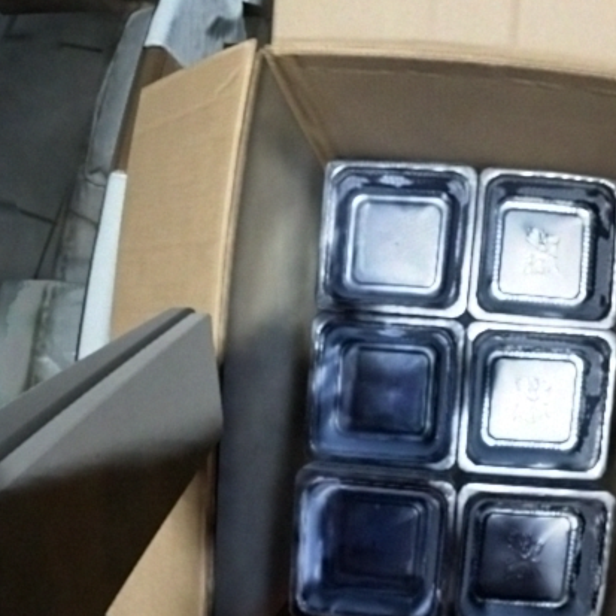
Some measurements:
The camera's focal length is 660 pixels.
How far do you reckon the spot at [472, 81] is from the spot at [252, 424] in inches? About 8.5 in
How far do you reckon the spot at [513, 220] is from the spot at [580, 224] in inches? About 1.9 in
How far do you reckon the spot at [257, 433] is from the spot at [3, 479] in inches? About 12.7 in
